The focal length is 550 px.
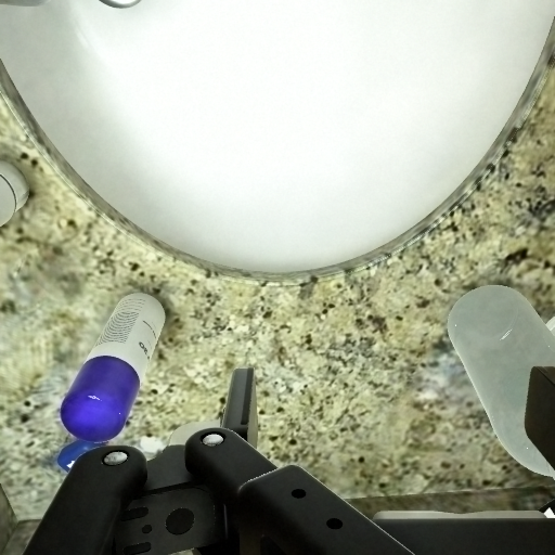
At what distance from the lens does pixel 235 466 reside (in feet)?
0.34

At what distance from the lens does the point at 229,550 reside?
0.373 feet

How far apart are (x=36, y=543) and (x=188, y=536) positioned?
34mm

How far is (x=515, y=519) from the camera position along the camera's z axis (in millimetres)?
93

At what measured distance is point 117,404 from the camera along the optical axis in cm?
29.3

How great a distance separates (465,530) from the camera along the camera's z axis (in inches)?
3.54

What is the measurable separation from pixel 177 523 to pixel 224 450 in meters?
0.02

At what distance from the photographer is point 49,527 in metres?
0.09

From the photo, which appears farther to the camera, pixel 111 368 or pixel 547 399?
pixel 111 368

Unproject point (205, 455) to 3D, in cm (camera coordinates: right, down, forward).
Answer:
(-1.4, 3.5, 10.7)

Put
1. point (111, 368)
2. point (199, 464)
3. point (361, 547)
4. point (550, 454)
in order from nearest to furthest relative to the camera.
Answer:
point (361, 547)
point (199, 464)
point (550, 454)
point (111, 368)

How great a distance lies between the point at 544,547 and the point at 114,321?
311 mm

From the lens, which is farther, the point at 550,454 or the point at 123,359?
the point at 123,359

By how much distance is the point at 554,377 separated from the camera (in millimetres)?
146

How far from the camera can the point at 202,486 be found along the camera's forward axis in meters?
0.11

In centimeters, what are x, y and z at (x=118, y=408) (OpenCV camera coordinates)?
(-8.5, 7.0, 29.4)

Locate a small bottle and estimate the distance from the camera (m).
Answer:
(136,325), 0.355 m
